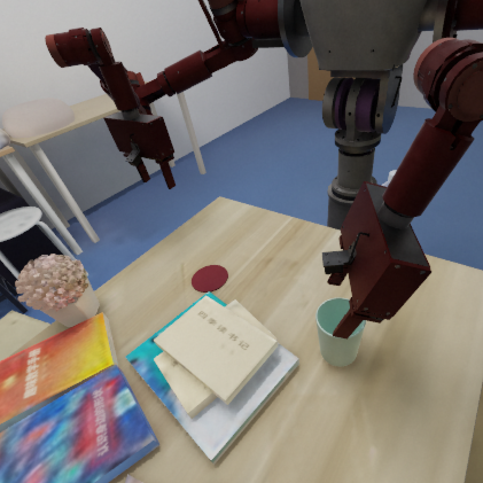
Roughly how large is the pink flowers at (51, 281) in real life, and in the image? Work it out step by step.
True span ≈ 16.5 cm
Edges: (24, 267), (98, 307)
Span in pixels = √((98 - 24)² + (307 - 267)²) = 84 px
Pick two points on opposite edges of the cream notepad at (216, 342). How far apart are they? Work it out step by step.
True span ≈ 12.6 cm
Edges: (190, 373), (238, 316)
Span in pixels = √((238 - 190)² + (373 - 316)²) = 75 px
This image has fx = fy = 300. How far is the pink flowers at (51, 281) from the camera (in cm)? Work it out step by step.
Depth = focal length × true span / span in pixels = 300 × 16.5 / 84 = 58.9 cm
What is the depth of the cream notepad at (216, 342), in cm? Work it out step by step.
Depth = focal length × true span / span in pixels = 300 × 12.6 / 75 = 50.4 cm
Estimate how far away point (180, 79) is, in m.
0.893
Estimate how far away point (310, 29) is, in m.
0.672
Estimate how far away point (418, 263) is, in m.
0.297
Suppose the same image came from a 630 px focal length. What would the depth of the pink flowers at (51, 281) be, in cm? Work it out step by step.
Depth = focal length × true span / span in pixels = 630 × 16.5 / 84 = 123.8 cm
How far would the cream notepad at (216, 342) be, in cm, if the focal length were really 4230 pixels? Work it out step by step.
Depth = focal length × true span / span in pixels = 4230 × 12.6 / 75 = 710.6 cm
